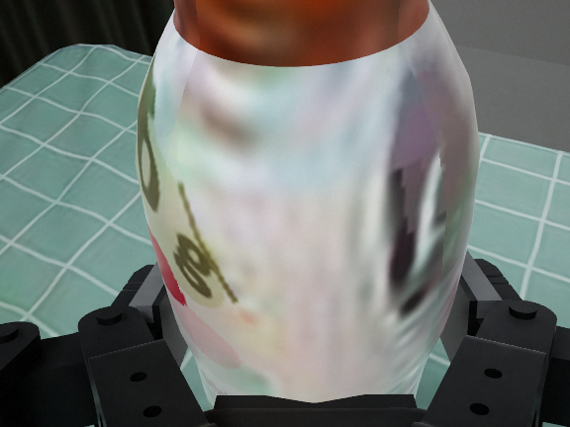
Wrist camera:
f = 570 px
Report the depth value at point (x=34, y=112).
Roughly 434 mm from the viewpoint.

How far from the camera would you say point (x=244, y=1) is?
Around 72 mm.

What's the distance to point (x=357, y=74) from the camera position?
Looks like 77 mm.

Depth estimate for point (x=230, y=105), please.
I'd say 79 mm.

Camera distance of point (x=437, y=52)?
85 mm.

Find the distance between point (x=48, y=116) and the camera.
Roughly 430 mm from the viewpoint.

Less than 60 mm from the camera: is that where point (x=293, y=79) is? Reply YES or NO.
NO

